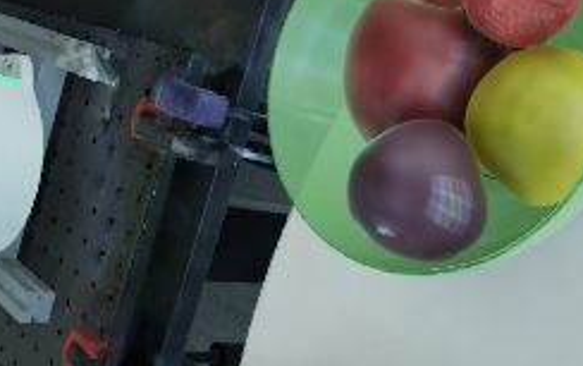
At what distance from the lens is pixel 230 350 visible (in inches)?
25.54

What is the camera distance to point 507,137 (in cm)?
28.5

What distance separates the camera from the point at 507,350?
35.7 centimetres

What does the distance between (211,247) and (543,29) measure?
1.018 feet

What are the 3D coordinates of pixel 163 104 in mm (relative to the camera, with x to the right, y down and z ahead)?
(-81, -50, 479)

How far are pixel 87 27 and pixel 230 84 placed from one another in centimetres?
17.9

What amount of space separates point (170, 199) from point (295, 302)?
149 mm

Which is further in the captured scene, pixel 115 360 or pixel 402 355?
pixel 115 360

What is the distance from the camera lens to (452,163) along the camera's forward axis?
0.29 m

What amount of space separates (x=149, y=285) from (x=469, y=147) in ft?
1.04

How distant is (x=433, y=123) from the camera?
0.979 feet

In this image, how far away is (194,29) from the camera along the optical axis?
1.811 ft

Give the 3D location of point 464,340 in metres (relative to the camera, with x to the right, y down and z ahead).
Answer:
(0.079, 0.073, 0.371)

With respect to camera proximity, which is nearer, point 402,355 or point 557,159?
point 557,159

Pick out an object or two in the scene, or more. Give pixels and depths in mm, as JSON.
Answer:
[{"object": "dark purple plum", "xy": [445, 204], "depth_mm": 284}]

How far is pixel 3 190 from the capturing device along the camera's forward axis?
21.76 inches

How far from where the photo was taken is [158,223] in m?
0.55
